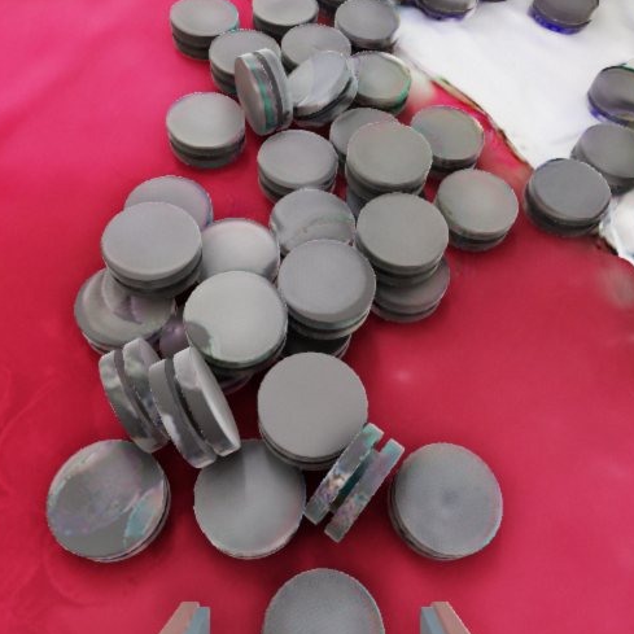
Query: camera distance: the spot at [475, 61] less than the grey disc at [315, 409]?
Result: No
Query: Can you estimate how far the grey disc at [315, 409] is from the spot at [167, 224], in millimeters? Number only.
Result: 83
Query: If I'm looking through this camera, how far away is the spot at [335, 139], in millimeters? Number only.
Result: 239
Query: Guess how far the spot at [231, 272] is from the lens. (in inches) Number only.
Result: 7.4
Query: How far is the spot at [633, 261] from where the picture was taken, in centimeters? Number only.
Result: 21.6
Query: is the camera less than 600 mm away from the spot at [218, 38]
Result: Yes
